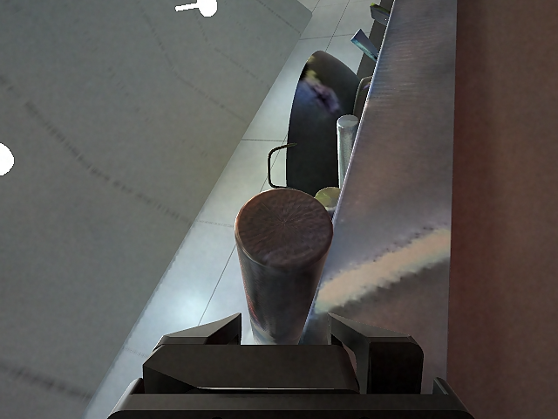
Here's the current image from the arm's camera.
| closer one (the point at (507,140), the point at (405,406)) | the point at (405,406) |
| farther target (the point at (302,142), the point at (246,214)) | the point at (302,142) |
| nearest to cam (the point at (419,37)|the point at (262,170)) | the point at (419,37) |
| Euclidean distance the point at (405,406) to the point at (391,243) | 18.2cm |
